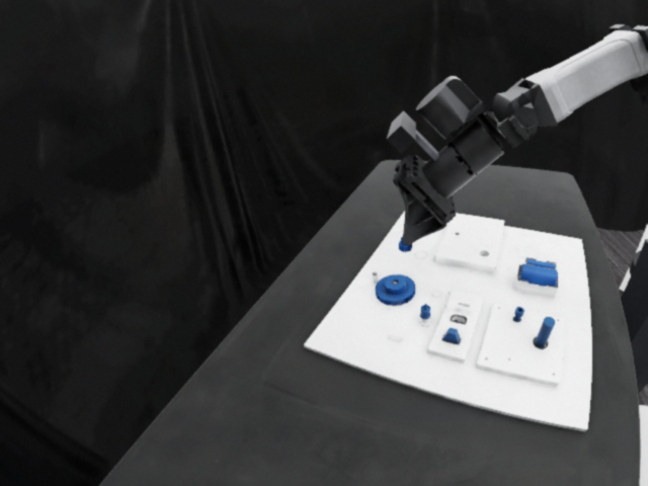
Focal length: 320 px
the large blue gear at pixel (404,289) distance from viewpoint: 45.8 cm
the large blue cylinder at pixel (533,272) vs pixel (628,371) nearer camera: pixel (628,371)
Euclidean the large blue cylinder at pixel (533,272)–pixel (412,176): 23.5 cm
range the large blue gear at pixel (404,289) to pixel (468,106): 27.1 cm
distance camera to pixel (520,324): 35.5 cm
measured depth of pixel (412,176): 38.2 cm
camera depth of pixel (632,72): 21.7 cm
